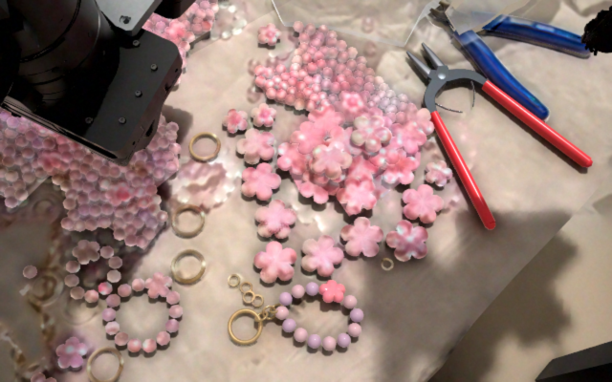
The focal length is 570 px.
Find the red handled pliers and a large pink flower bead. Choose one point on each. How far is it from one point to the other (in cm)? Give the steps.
Red handled pliers: at (434, 86), depth ~ 41.7 cm
Large pink flower bead: at (366, 130), depth ~ 38.7 cm
Difference in the image plane ~ 6.3 cm
Depth difference = 41.7 - 38.7 = 3.0 cm
Straight-line distance = sqrt(difference in the image plane**2 + depth difference**2) = sqrt(6.3**2 + 3.0**2) = 7.0 cm
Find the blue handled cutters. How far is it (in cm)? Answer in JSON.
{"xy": [510, 85], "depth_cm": 41.5}
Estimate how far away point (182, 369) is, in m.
0.352
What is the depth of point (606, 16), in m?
0.237
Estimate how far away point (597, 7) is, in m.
0.451
